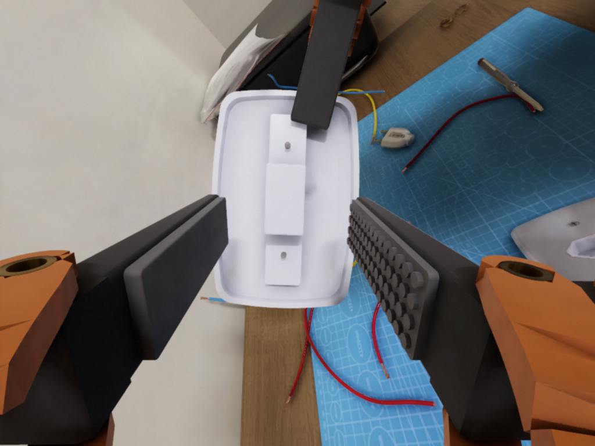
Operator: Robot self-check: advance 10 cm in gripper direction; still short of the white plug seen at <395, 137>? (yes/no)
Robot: yes
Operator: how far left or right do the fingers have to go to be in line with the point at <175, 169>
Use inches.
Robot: left by 8.3 in
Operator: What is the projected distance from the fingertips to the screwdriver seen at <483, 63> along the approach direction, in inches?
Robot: 12.0 in
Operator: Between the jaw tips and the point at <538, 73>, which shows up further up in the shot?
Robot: the point at <538, 73>
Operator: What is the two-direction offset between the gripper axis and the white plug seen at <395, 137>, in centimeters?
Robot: right by 16.1 cm, then up by 3.5 cm
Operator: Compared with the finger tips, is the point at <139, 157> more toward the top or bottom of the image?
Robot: top
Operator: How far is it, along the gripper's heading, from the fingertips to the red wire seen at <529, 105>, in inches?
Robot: 8.5 in
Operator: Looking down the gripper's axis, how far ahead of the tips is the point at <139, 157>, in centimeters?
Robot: 33.5 cm
